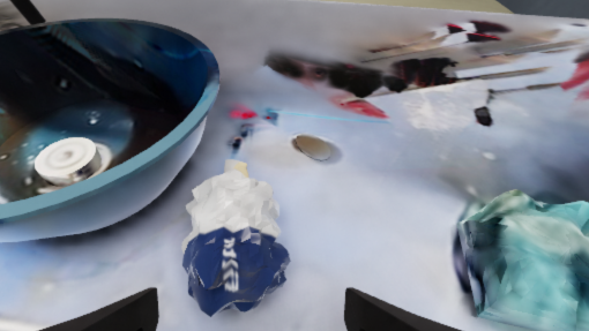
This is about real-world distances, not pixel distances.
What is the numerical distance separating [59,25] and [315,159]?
26.0cm

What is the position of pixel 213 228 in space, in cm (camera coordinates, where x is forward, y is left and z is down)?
(13.4, 4.4, 3.3)

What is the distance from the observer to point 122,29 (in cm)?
23.0

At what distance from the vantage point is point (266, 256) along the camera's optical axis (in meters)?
0.135

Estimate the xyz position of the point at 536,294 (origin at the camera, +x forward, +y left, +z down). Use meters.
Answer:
(0.168, -0.124, 0.069)

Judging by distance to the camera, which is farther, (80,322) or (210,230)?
(210,230)

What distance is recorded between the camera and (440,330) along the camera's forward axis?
0.067 meters

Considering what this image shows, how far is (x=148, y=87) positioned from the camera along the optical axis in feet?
0.825

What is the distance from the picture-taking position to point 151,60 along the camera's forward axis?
0.797 ft

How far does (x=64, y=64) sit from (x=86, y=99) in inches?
1.42

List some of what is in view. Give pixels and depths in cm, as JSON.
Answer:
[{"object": "small oval disc", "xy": [315, 149], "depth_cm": 25.2}]

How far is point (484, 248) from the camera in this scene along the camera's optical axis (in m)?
0.191

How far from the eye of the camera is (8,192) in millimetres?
163

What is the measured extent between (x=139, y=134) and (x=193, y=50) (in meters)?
0.087

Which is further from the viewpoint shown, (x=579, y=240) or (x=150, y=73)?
(x=150, y=73)

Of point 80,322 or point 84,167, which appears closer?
point 80,322

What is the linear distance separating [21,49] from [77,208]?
20.3 cm

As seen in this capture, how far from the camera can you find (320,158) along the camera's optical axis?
9.63 inches
